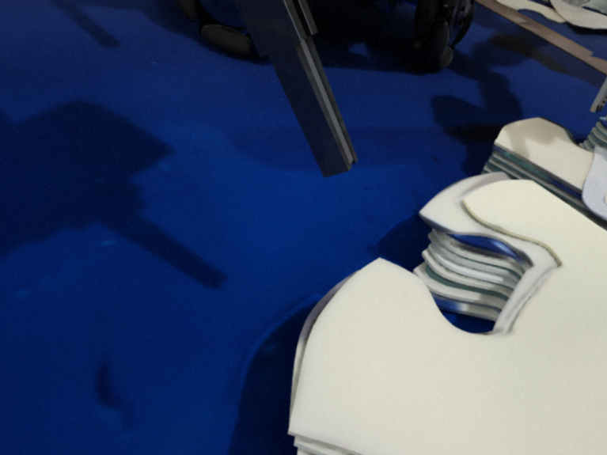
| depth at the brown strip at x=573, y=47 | 96 cm |
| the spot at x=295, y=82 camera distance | 22 cm |
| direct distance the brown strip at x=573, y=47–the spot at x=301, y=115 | 92 cm |
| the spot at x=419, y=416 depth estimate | 23 cm |
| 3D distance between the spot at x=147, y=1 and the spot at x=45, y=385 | 60 cm |
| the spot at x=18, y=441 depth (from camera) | 25 cm |
